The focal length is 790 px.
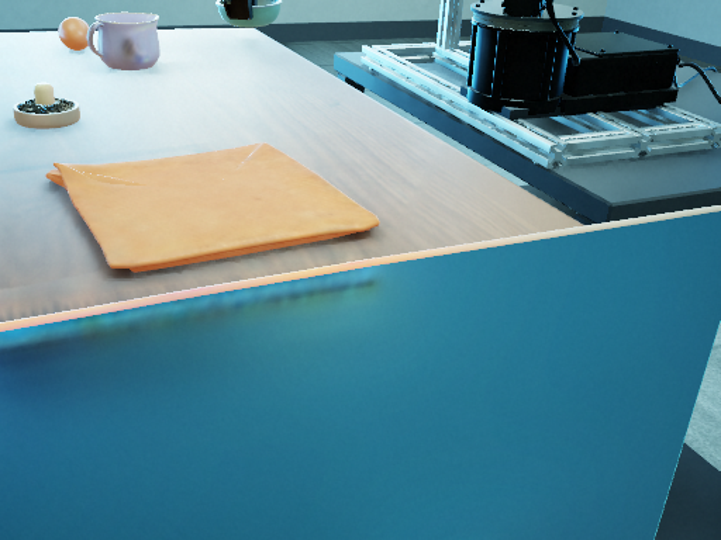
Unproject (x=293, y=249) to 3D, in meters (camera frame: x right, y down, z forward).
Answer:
(-0.035, -0.011, 0.416)

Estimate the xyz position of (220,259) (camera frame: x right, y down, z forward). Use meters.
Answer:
(-0.071, -0.005, 0.401)

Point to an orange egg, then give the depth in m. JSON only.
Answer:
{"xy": [69, 28], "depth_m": 0.776}

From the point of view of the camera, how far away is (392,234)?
440 millimetres

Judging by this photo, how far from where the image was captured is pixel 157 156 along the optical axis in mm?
532

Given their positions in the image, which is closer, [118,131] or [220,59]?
[118,131]

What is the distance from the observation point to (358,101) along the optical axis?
2.245ft

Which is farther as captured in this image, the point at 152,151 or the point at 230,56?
the point at 230,56

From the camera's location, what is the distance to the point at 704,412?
149.5 centimetres

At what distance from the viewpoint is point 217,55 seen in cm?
81.5

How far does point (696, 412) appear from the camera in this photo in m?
1.493

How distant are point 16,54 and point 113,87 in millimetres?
162

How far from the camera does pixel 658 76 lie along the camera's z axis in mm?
745

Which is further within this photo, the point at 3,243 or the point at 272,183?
the point at 272,183

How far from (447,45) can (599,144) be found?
0.343m

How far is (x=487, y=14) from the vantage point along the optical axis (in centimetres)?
67.9

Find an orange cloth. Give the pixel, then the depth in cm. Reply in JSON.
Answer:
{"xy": [218, 217], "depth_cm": 42.9}

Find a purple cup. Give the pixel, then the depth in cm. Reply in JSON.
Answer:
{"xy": [131, 49], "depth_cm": 72.2}

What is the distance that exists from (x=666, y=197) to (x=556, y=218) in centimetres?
18.5

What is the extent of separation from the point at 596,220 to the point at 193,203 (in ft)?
1.048
